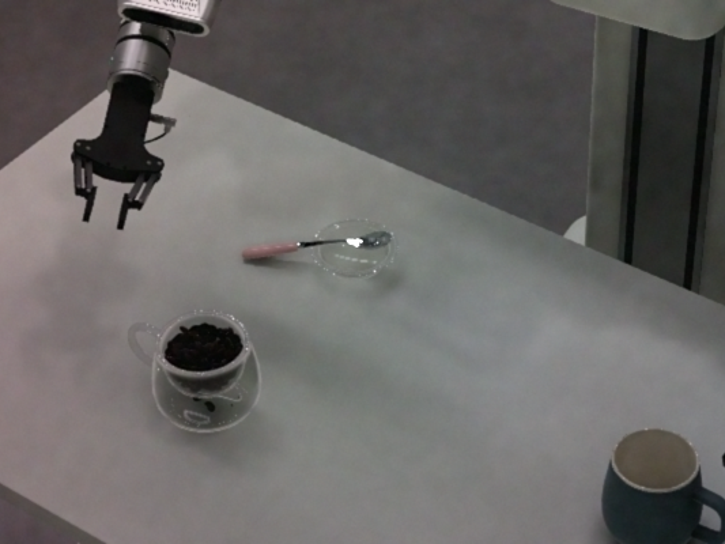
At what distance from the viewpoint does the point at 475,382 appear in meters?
2.12

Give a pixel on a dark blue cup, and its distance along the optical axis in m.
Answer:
(663, 464), 1.980 m

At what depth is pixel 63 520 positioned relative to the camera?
79.08 inches

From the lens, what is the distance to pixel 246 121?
2452mm

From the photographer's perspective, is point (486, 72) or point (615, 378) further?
point (486, 72)

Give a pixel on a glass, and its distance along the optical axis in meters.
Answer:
(235, 401), 2.057 meters

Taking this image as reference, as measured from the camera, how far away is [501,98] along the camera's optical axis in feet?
12.12

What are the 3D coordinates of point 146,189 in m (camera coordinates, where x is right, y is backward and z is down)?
(-0.208, -2.081, -0.079)

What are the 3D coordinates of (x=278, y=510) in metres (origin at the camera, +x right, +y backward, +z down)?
(-0.078, -2.006, 0.222)

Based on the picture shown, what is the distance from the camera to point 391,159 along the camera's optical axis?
357.8cm

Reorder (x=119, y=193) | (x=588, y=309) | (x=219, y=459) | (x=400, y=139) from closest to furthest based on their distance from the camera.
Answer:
(x=219, y=459)
(x=588, y=309)
(x=119, y=193)
(x=400, y=139)

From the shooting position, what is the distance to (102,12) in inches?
154.52

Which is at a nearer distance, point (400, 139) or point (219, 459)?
point (219, 459)

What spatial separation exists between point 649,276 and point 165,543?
0.59 metres

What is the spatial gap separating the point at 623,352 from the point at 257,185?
46.6cm

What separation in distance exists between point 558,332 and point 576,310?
0.123ft

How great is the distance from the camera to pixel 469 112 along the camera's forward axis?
12.034ft

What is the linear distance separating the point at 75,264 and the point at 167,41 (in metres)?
0.28

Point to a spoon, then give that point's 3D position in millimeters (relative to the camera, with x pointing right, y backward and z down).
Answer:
[369, 244], at (7, -2243, -29)

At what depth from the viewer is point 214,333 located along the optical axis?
6.849 ft
